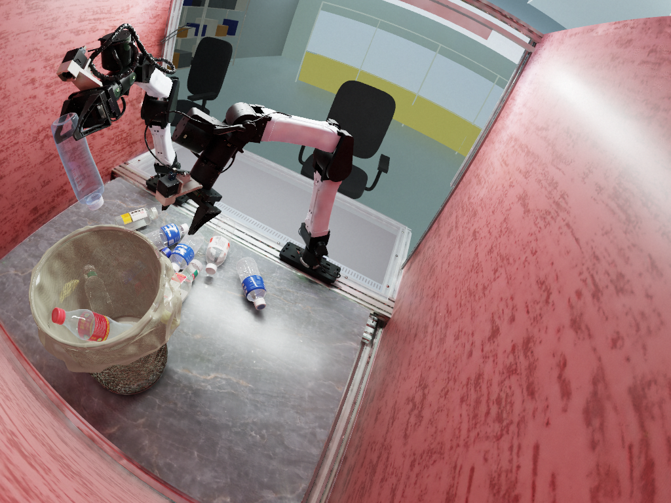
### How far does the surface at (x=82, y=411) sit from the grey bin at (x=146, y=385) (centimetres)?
Looks like 17.8cm.

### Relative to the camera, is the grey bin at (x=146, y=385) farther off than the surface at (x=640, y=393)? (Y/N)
Y

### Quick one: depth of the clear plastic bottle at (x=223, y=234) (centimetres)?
It's 88.3cm away.

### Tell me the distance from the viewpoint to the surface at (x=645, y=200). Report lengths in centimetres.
Close to 16.6cm.

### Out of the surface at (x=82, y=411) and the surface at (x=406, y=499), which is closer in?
Going with the surface at (x=406, y=499).

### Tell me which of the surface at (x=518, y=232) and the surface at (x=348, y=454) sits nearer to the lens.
Pretty sure it's the surface at (x=518, y=232).

